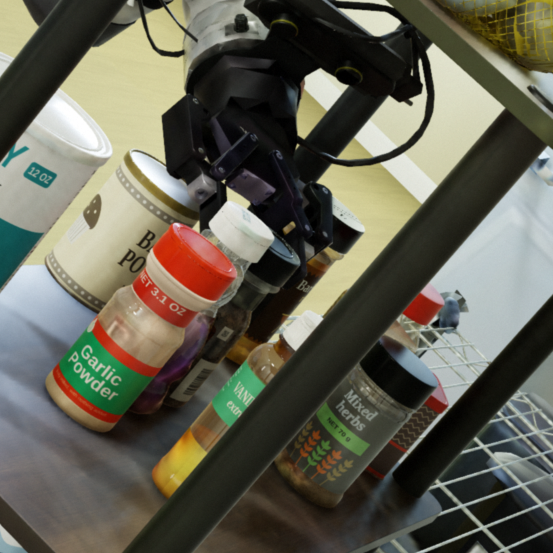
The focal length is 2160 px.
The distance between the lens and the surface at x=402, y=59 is 1.54 metres.
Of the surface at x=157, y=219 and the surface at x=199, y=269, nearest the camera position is the surface at x=199, y=269.
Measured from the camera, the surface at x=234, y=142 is 1.49 metres away.
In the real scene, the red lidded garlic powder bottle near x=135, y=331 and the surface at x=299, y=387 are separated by 0.21 metres, point to point.
